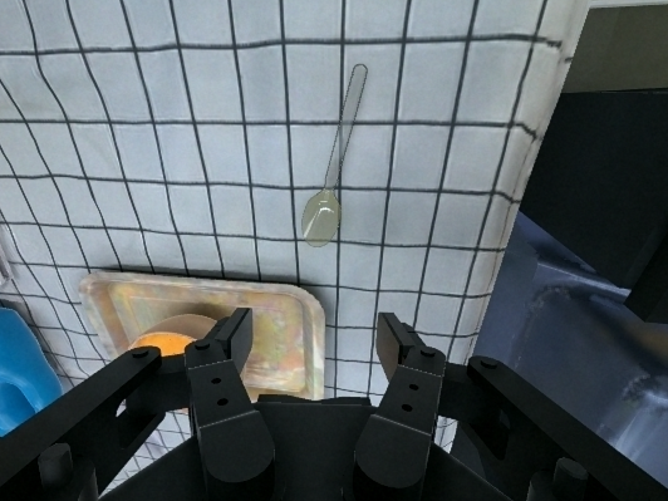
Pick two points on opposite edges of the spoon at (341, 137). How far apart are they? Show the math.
Real size ≈ 13.4 cm
Opposite edges: (314, 247), (359, 64)
Size in the image = sqrt((359 - 314)^2 + (247 - 64)^2) = 188 px
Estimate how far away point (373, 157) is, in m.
0.22
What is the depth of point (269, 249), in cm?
27.3
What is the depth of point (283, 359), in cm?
33.8
